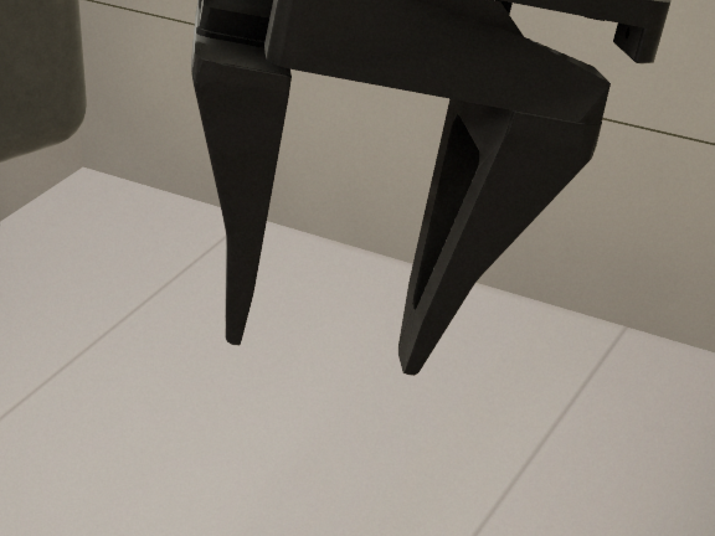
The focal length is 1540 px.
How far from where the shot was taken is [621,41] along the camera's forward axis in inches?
12.96

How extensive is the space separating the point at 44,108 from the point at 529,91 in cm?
49.5

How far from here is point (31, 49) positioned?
2.467 feet

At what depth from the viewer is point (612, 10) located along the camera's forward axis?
1.028ft

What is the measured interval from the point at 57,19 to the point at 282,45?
0.471 m

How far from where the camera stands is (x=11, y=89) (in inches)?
29.70

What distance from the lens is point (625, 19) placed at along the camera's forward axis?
1.031 ft

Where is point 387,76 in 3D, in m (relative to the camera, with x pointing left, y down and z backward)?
(-0.006, -0.039, -0.314)

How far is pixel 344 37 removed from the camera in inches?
12.21

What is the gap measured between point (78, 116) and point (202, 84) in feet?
1.622

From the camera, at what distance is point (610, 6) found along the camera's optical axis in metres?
0.313

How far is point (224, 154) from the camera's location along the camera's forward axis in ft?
1.059

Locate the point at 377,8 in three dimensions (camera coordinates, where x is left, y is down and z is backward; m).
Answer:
(-0.004, -0.052, -0.309)

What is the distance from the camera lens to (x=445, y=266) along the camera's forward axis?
34.7 centimetres

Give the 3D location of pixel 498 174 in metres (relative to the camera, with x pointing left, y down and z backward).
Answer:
(-0.030, -0.020, -0.327)
